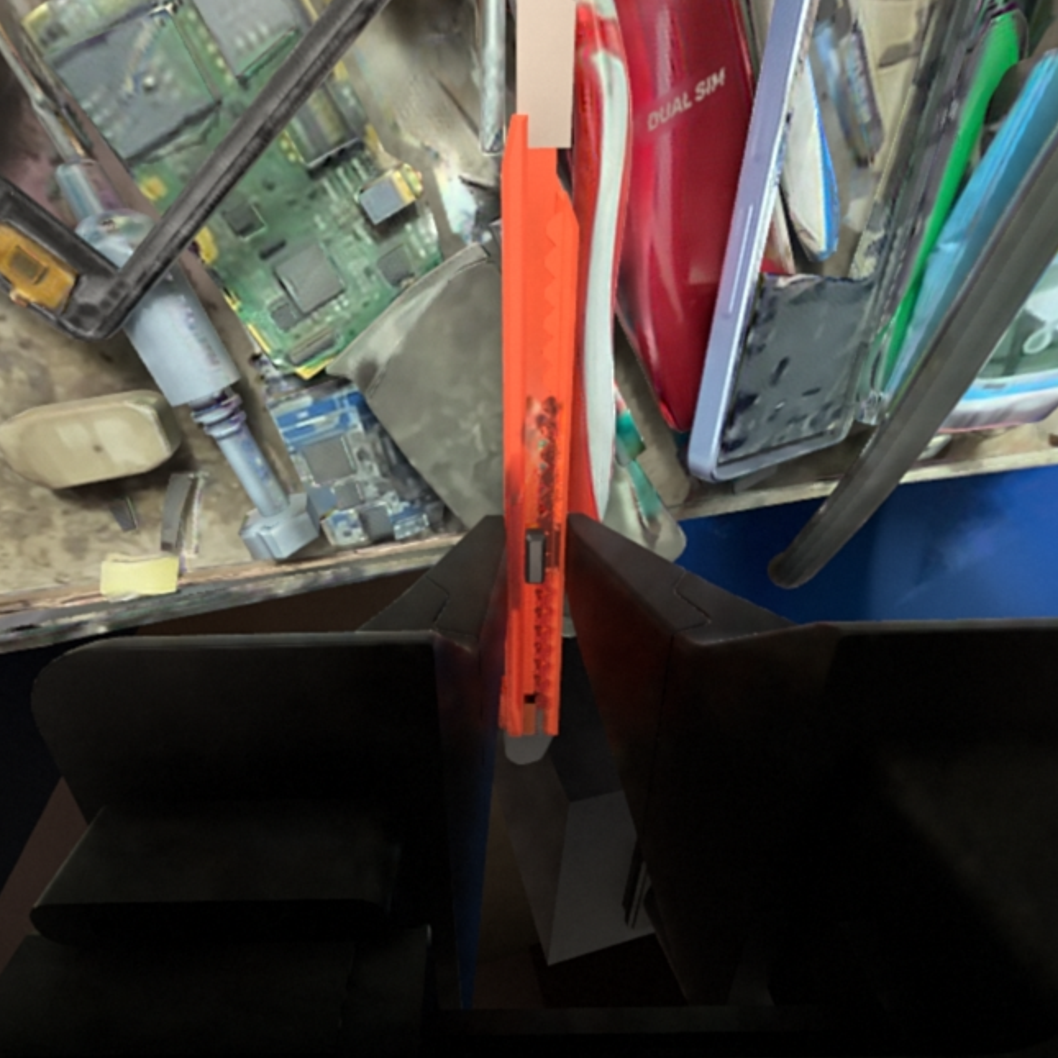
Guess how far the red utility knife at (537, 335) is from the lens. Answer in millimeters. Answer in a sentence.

Looking through the camera, the red utility knife at (537, 335) is about 90 mm away.

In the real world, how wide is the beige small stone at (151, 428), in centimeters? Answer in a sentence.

The width across the beige small stone at (151, 428) works out to 1.9 cm.

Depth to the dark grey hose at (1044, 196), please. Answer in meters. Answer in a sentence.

The dark grey hose at (1044, 196) has a depth from the camera of 0.109 m.

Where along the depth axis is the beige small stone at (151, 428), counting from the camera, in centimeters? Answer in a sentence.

Relative to the camera, the beige small stone at (151, 428) sits at a depth of 12.0 cm.

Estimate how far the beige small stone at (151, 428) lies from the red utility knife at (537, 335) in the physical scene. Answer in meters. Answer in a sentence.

Measured point to point, the red utility knife at (537, 335) and the beige small stone at (151, 428) are 0.091 m apart.

